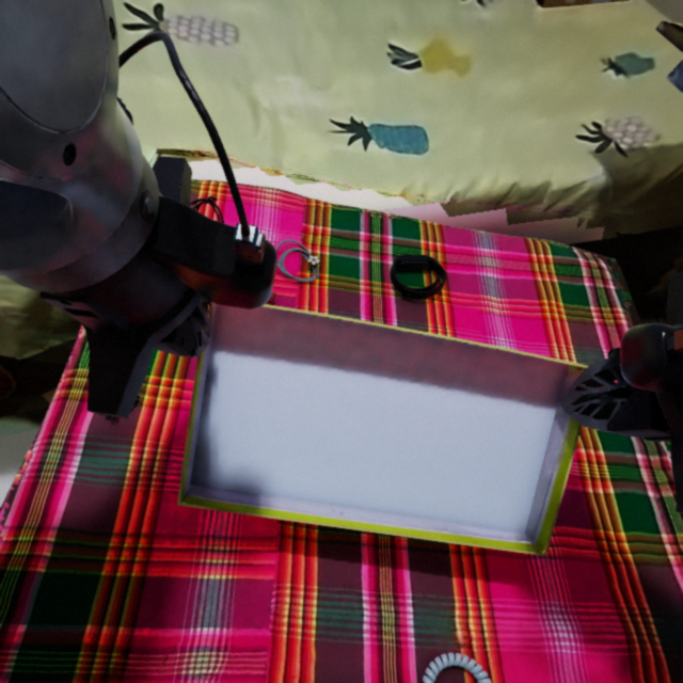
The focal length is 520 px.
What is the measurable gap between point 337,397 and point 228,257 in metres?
0.197

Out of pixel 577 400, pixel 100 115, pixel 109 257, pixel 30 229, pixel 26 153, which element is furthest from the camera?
pixel 577 400

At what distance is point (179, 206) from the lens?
222mm

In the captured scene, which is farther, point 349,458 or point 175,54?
point 349,458

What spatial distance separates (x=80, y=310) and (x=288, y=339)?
179 millimetres

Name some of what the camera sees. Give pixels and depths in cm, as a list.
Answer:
- open box tray [265, 381]: 40.0 cm
- spiral hair tie [429, 679]: 38.2 cm
- black wristband [430, 261]: 61.8 cm

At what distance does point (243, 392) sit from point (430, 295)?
11.04 inches

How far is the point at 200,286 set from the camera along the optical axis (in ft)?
0.795

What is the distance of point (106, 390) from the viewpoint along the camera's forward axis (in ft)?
0.845

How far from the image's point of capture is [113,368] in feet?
0.850

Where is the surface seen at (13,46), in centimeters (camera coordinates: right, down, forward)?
(-7.2, -6.5, 11.4)

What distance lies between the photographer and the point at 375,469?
1.365 ft

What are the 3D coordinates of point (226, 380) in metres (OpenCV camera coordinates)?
(-0.088, 0.030, 0.398)

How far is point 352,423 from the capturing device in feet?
1.344

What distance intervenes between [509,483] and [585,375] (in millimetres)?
110

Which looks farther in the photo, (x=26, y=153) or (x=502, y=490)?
(x=502, y=490)

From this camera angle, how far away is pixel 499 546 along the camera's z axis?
0.403 m

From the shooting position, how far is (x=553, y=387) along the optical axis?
418 millimetres
